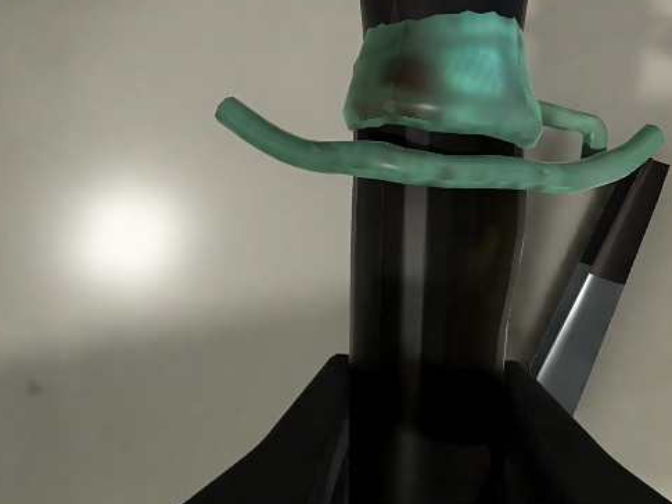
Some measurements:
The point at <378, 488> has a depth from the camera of 104 millimetres.
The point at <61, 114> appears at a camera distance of 200 millimetres.
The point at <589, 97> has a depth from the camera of 188 millimetres.
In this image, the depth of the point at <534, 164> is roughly 94 millimetres.
